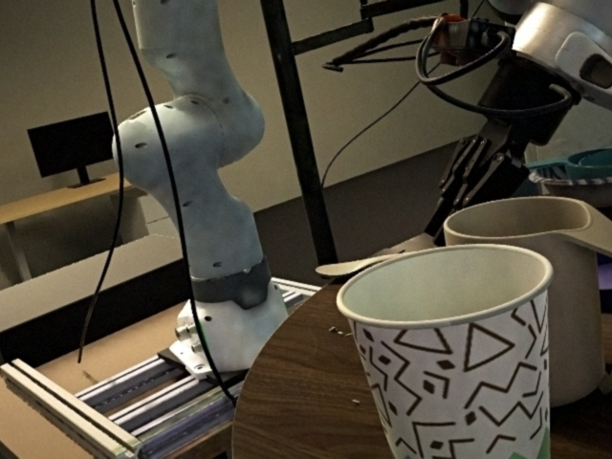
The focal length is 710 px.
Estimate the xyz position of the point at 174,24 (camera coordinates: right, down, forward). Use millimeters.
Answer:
(-166, -258, 899)

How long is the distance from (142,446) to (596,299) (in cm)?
66.9

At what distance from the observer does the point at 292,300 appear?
50.38 inches

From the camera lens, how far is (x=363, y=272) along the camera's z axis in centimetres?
32.4

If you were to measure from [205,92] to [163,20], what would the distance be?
0.117 metres

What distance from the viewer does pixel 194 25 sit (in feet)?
2.977

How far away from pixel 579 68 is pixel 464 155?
0.429ft

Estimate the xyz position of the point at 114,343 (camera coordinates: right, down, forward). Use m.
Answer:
(-0.363, 0.216, 1.353)

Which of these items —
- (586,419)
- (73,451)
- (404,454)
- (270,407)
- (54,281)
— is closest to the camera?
(404,454)

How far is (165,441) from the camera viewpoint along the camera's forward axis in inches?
36.52

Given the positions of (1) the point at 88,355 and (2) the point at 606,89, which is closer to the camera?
(2) the point at 606,89

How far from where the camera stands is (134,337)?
1.364 metres

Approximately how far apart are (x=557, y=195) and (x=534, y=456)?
50.8cm

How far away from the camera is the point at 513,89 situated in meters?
0.626

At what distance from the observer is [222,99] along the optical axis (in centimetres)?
97.7

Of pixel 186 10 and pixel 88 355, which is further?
pixel 88 355

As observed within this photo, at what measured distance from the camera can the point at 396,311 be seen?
0.334 metres

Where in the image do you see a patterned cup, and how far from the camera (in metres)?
[427,339], 0.259 metres
